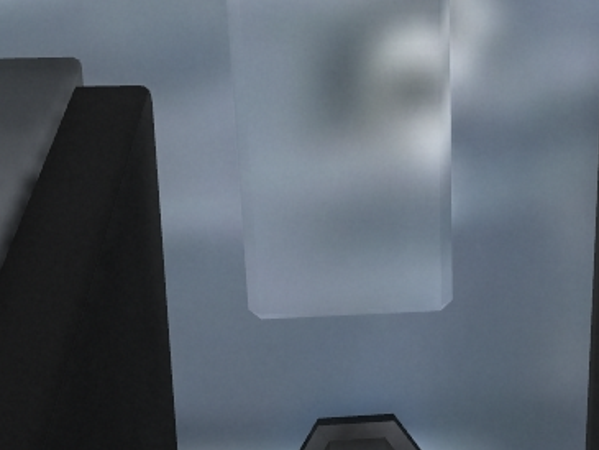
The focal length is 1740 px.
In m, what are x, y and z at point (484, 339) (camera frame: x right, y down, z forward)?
(0.009, 0.006, 0.085)

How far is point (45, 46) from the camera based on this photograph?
79mm

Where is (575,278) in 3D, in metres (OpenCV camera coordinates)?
(0.013, 0.003, 0.084)

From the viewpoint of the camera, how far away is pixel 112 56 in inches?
3.10

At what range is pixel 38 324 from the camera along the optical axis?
52mm

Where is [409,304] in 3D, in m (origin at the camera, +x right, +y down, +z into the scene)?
(0.005, 0.003, 0.072)

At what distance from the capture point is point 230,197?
8.2 centimetres

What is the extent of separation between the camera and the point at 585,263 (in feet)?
0.274

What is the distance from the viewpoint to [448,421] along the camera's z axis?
88 millimetres

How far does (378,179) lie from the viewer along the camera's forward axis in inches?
2.73

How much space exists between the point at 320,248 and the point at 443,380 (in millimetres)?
18

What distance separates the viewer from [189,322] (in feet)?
0.279

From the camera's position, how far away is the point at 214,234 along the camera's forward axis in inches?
3.26

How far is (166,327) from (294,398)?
0.013 metres
